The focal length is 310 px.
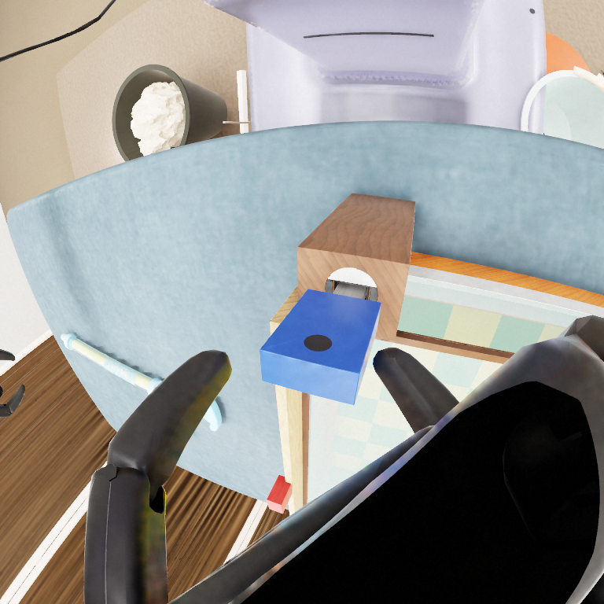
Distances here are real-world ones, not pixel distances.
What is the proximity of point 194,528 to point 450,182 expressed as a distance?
1.229m

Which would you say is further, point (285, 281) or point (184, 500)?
point (184, 500)

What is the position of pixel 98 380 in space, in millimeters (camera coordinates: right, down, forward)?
(-471, 181, 604)

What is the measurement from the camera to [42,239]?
1.338 ft

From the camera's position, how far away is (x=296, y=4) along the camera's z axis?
6.57 inches

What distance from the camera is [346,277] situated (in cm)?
12.6

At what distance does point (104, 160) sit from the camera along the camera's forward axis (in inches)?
46.19

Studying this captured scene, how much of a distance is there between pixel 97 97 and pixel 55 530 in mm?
1718

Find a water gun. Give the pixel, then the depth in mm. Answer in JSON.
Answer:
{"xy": [125, 372], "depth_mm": 459}

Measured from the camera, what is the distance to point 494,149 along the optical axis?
0.160 meters

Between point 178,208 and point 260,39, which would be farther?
point 260,39

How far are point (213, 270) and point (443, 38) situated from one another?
34.5 cm

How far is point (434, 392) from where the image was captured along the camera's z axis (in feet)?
0.251

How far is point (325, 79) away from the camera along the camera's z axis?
511 millimetres

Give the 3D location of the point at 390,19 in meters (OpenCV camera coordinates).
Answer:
(0.079, -0.252, 0.190)

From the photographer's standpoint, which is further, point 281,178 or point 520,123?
point 520,123

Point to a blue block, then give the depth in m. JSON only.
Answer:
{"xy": [302, 355], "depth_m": 0.083}

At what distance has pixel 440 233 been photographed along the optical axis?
20.4 centimetres

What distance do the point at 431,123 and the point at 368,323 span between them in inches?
6.17
